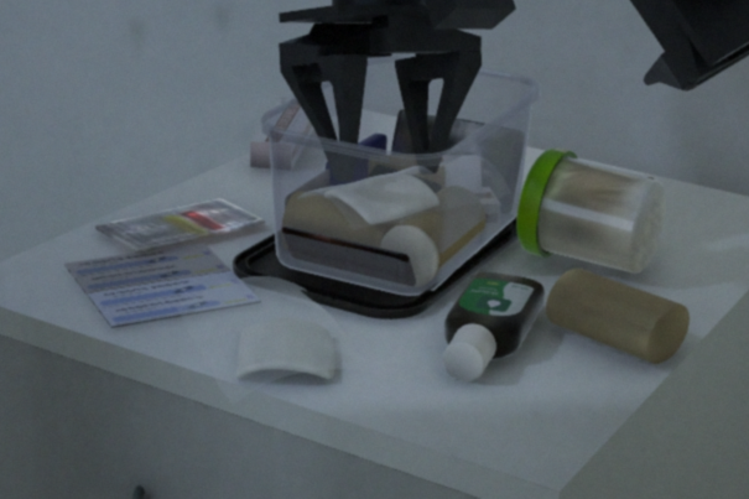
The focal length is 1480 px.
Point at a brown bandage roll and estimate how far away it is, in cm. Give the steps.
Location: (636, 328)
Opposite edges: (552, 288), (683, 340)
Apparent size = sqrt((683 - 552)**2 + (340 - 288)**2) = 141 px
Real size ~ 8.0 cm
Distance from the camera = focal length * real size / apparent size = 1480 * 8.0 / 141 = 84.0 cm
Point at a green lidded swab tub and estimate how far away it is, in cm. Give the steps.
Location: (628, 227)
Opposite edges: (590, 262), (613, 168)
Apparent size = sqrt((613 - 590)**2 + (262 - 168)**2) = 97 px
Real size ~ 6.1 cm
Distance from the camera = focal length * real size / apparent size = 1480 * 6.1 / 97 = 93.1 cm
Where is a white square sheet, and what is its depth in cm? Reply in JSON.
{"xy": [243, 352], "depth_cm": 78.7}
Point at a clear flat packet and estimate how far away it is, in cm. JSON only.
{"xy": [150, 228], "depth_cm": 94.8}
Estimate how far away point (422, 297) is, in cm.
87.6
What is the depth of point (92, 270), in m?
0.890
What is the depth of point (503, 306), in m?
0.827
